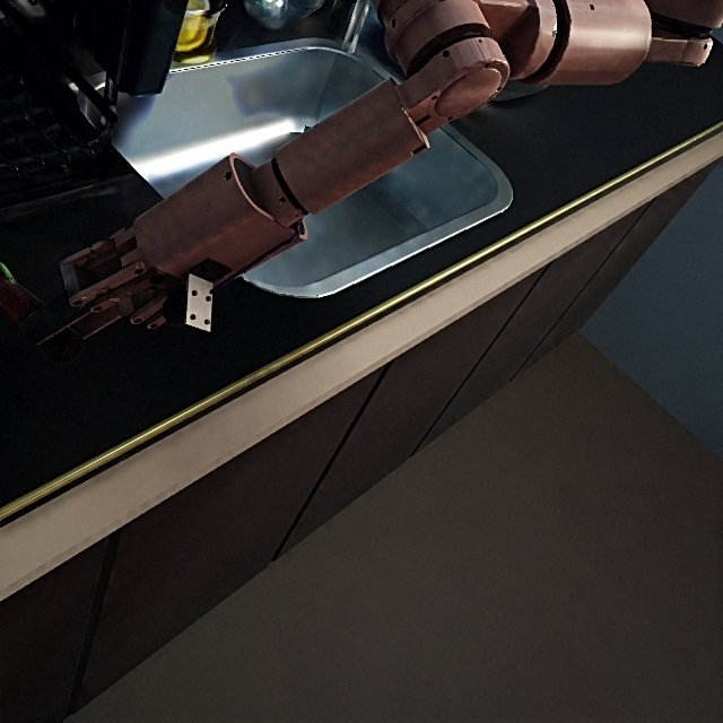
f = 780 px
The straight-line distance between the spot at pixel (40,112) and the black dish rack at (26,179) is 13 centimetres.
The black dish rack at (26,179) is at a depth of 75 centimetres.
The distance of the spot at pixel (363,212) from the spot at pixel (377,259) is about 33 centimetres.
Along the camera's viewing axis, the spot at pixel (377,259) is 90 centimetres out.
